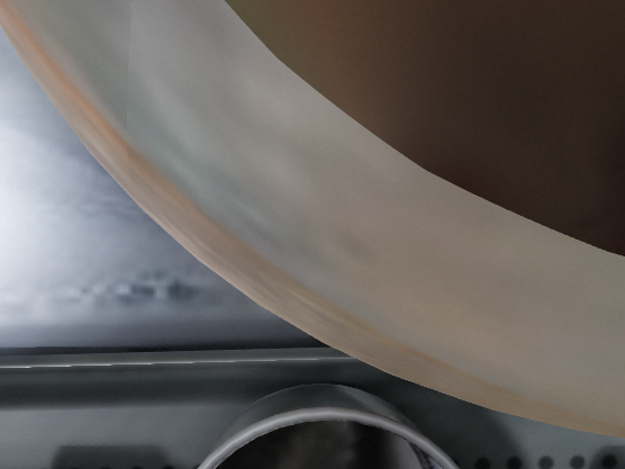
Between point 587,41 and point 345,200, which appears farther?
point 587,41

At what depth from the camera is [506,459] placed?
12.1 centimetres

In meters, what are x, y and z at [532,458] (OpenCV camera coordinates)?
(0.035, 0.035, 0.122)

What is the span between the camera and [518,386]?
0.104ft

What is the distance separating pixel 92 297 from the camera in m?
0.121

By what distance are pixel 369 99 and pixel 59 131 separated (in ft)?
0.160

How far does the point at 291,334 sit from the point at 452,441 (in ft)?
0.100

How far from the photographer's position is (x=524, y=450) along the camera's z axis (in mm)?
122

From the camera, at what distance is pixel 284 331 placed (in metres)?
0.122

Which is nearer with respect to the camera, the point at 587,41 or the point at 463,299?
the point at 463,299

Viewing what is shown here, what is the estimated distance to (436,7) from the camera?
0.121 meters

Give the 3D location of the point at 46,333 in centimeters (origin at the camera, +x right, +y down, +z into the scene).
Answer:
(-4.3, 1.6, 12.1)

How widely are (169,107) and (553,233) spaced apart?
0.043ft

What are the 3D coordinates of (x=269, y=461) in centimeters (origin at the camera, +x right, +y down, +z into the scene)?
(-0.7, 3.6, 11.9)

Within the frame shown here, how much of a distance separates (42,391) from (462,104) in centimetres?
8.0

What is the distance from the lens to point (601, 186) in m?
0.123

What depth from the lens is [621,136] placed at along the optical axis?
4.84 inches

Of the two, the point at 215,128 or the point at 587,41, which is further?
the point at 587,41

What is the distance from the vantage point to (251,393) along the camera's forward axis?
0.392ft
